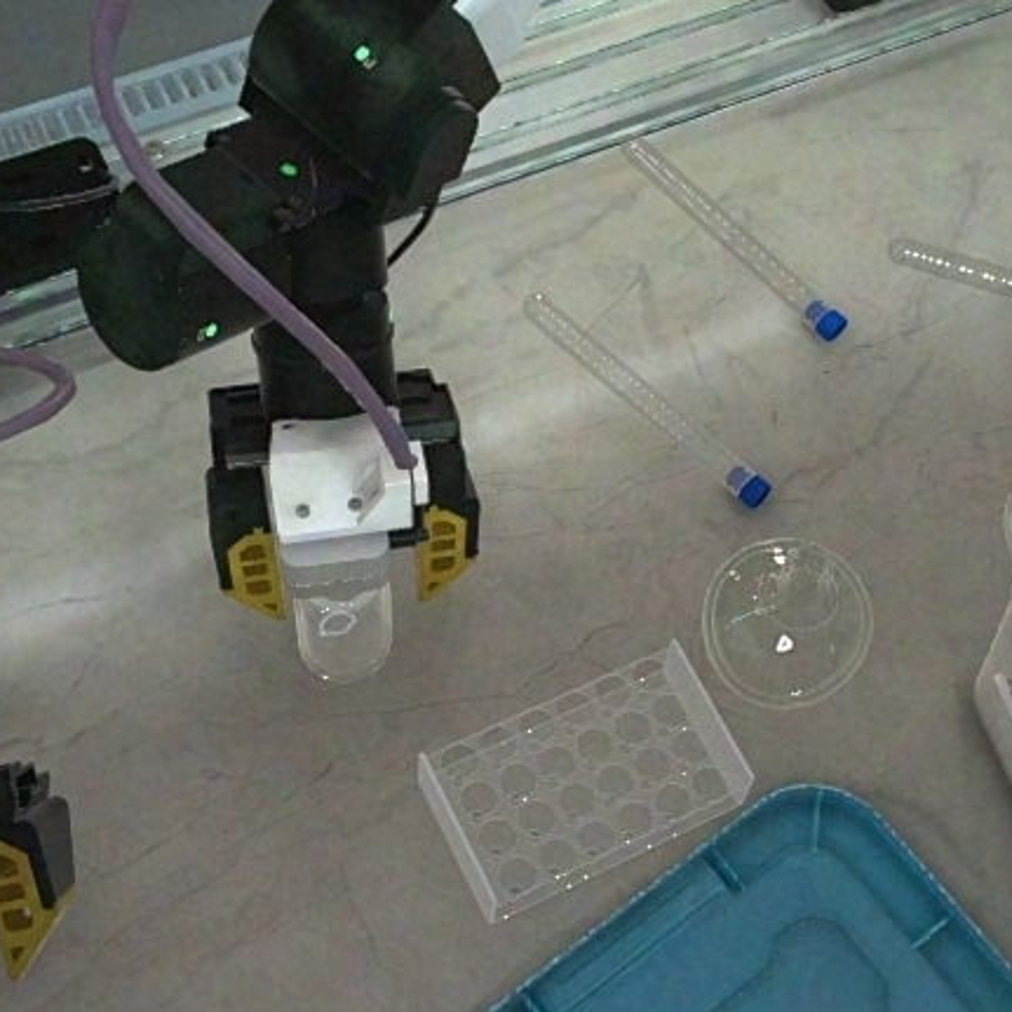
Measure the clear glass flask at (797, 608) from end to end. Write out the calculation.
Real span ≈ 7.8 cm
Edges: (724, 683), (844, 562)
Span in the image = sqrt((844 - 724)^2 + (683 - 562)^2) = 170 px
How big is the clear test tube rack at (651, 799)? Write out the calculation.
Real span ≈ 13.5 cm
Edges: (449, 842), (718, 713)
Span in the image = sqrt((718 - 449)^2 + (842 - 713)^2) = 298 px
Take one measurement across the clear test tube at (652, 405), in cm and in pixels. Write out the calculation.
Real span ≈ 14.9 cm
Edges: (526, 298), (744, 483)
Span in the image = sqrt((744 - 526)^2 + (483 - 298)^2) = 286 px
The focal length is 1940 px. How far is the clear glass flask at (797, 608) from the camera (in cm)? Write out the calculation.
Distance = focal length * real span / span in the image = 1940 * 7.8 / 170 = 89.0 cm
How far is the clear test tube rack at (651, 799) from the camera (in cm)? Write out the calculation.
Distance = focal length * real span / span in the image = 1940 * 13.5 / 298 = 87.9 cm
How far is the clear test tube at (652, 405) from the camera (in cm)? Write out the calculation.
Distance = focal length * real span / span in the image = 1940 * 14.9 / 286 = 101.1 cm
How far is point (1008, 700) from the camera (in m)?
0.762
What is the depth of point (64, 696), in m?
0.891
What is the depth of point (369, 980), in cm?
84.2
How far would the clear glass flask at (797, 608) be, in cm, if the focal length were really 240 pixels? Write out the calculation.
Distance = focal length * real span / span in the image = 240 * 7.8 / 170 = 11.0 cm
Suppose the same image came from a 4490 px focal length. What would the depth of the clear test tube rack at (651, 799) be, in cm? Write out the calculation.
Distance = focal length * real span / span in the image = 4490 * 13.5 / 298 = 203.4 cm
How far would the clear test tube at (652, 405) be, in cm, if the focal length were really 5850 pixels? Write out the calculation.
Distance = focal length * real span / span in the image = 5850 * 14.9 / 286 = 304.8 cm
